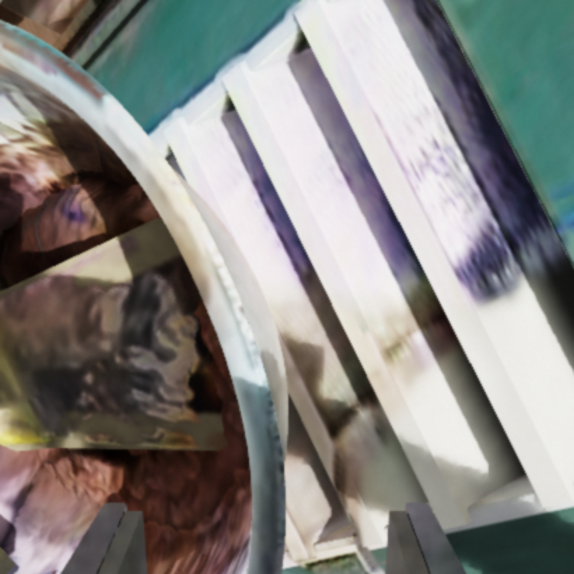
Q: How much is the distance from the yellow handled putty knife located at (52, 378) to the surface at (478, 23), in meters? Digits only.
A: 0.193
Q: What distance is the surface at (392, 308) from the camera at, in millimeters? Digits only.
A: 247
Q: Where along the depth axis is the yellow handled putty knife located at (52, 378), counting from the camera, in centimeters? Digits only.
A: 20.1
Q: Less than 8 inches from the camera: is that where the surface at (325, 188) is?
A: no
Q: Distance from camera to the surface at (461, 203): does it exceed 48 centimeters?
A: no
